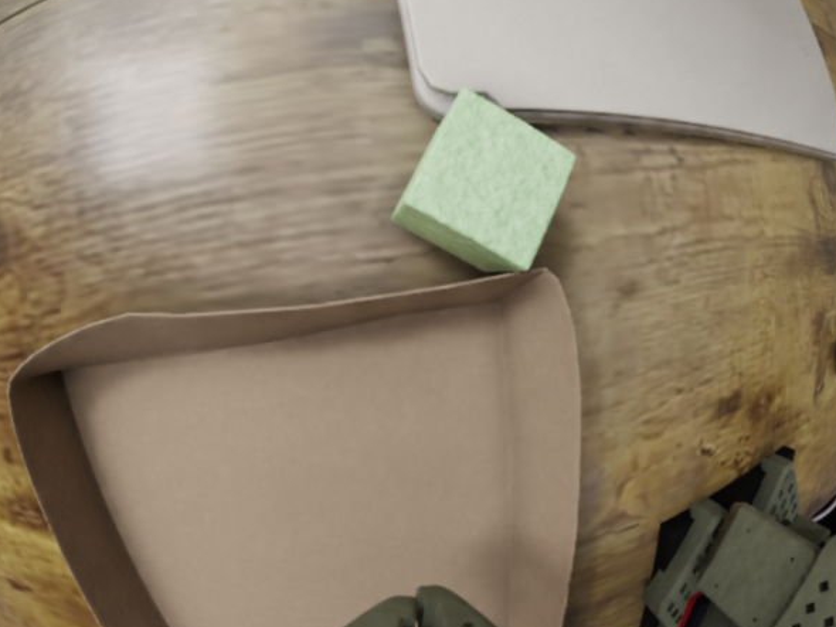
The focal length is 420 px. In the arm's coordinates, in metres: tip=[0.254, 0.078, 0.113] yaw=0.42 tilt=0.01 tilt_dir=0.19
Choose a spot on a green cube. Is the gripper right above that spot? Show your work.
Green cube: pixel (502, 190)
Going straight down, the gripper lands at: (339, 465)
Offset right in the image ≈ 0.038 m
Offset up in the image ≈ 0.080 m
Image right, in the arm's axes = (cos(yaw), sin(yaw)) = (cos(0.42), sin(0.42)) = (0.913, 0.408)
Image up, in the arm's axes = (-sin(yaw), cos(yaw)) = (-0.408, 0.913)
Move = offset right × image right + offset up × image up = 0.038 × (0.913, 0.408) + 0.080 × (-0.408, 0.913) = (0.002, 0.089) m
Target = tip + move = (0.254, 0.078) + (0.002, 0.089) = (0.256, 0.167) m
Distance to move = √(0.002² + 0.089²) = 0.089 m
Lined up (within 0.02 m)? 0.089 ≥ 0.02, so no
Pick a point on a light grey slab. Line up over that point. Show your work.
Light grey slab: pixel (646, 23)
Going straight down, the gripper lands at: (339, 465)
Offset right in the image ≈ 0.116 m
Offset up in the image ≈ 0.159 m
Image right, in the arm's axes = (cos(yaw), sin(yaw)) = (cos(0.42), sin(0.42)) = (0.913, 0.408)
Image up, in the arm's axes = (-sin(yaw), cos(yaw)) = (-0.408, 0.913)
Move = offset right × image right + offset up × image up = 0.116 × (0.913, 0.408) + 0.159 × (-0.408, 0.913) = (0.041, 0.192) m
Target = tip + move = (0.254, 0.078) + (0.041, 0.192) = (0.295, 0.270) m
Distance to move = √(0.041² + 0.192²) = 0.196 m
Lined up before the move (within 0.02 m)? 0.196 ≥ 0.02, so no
